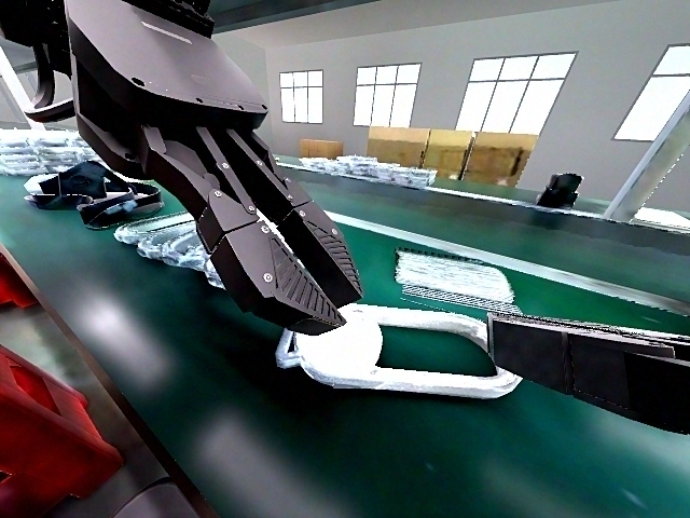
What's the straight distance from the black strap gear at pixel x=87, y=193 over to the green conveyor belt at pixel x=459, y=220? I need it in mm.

approx. 703 mm

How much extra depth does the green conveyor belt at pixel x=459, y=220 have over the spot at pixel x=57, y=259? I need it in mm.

approx. 227 mm

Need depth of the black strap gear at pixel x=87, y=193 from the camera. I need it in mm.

approx. 367 mm

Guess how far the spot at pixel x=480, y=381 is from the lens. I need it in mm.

approx. 132 mm

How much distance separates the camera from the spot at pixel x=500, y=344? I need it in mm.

approx. 114 mm

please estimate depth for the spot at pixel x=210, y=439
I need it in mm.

approx. 110 mm

